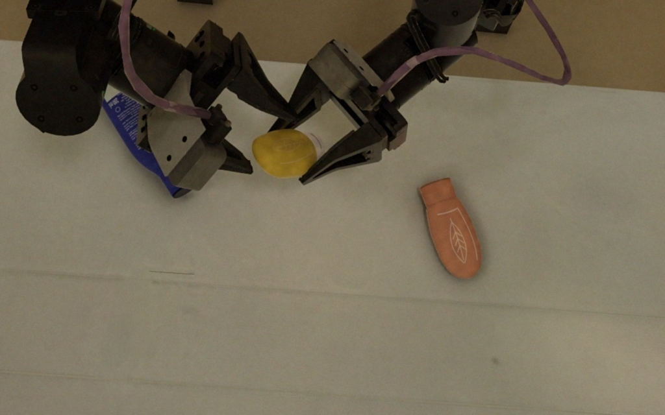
Q1. How much distance separates the camera from point column 507, row 148? In inches, please. Just the number.
A1. 39.6

Q2. Quick one: depth of the yellow bottle near column 291, row 149? In inches, please. Just the number.
A2. 31.7

Q3. How far back from the lens is point column 508, row 109? In inches, please. Just the number.
A3. 40.1

Q4. Under 25 inches from the camera, the orange-brown bottle near column 452, row 227?
A4. No

Q5. distance from camera to point column 357, row 219? In inches, please. Just the number.
A5. 38.4

Q6. Estimate how far from the lens point column 195, row 327 is. In inches, please. Just the number.
A6. 37.0

Q7. Compute the depth of point column 91, row 349 in camera coordinates. In inches, please. Just the number.
A7. 36.6

